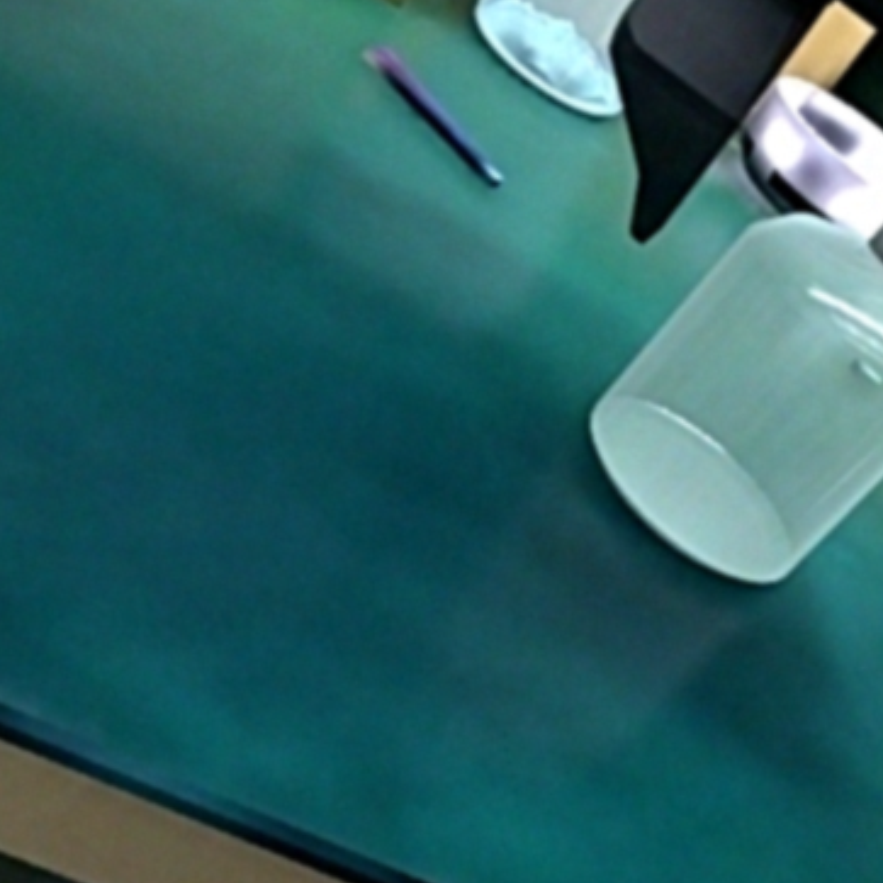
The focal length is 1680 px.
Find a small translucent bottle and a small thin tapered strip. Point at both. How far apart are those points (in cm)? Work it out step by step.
Small translucent bottle: pixel (709, 407), depth ~ 27.8 cm
Small thin tapered strip: pixel (412, 96), depth ~ 37.8 cm
Offset in the image plane ~ 8.1 cm
Depth offset = 37.8 - 27.8 = 10.0 cm
Straight-line distance = sqrt(offset in the image plane**2 + depth offset**2) = sqrt(8.1**2 + 10.0**2) = 12.9 cm
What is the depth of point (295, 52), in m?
0.36
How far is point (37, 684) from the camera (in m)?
0.18
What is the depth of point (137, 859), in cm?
20.1
